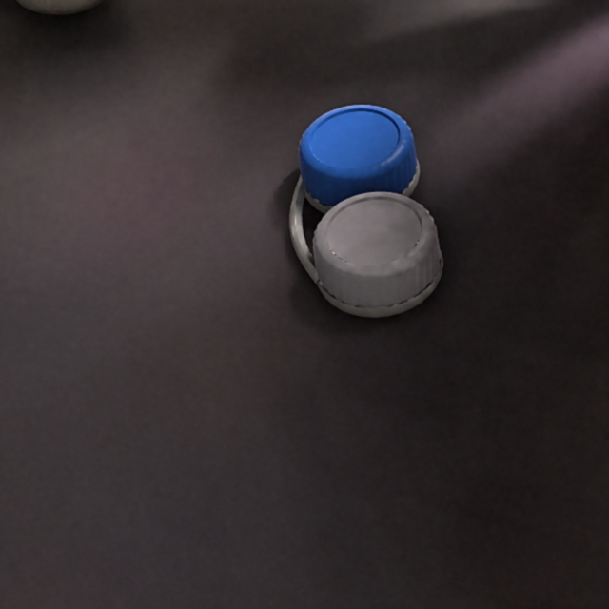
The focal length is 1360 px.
<question>Find which of the spot at pixel x=564, y=260 and the spot at pixel x=264, y=551 lies farther from the camera.</question>
<answer>The spot at pixel x=564, y=260</answer>
<question>How far does the spot at pixel x=193, y=148 sit from the spot at pixel x=459, y=313 in cm?</question>
<answer>~9.6 cm</answer>
<question>Depth estimate for the spot at pixel x=193, y=148, please. In cm, please.</question>
<answer>~37.1 cm</answer>
<question>the spot at pixel x=459, y=313 vs the spot at pixel x=231, y=45, which is further away</question>
<answer>The spot at pixel x=231, y=45</answer>
<question>What's the z-distance of the spot at pixel x=215, y=420 from the camera in cm?</question>
<answer>~30.6 cm</answer>
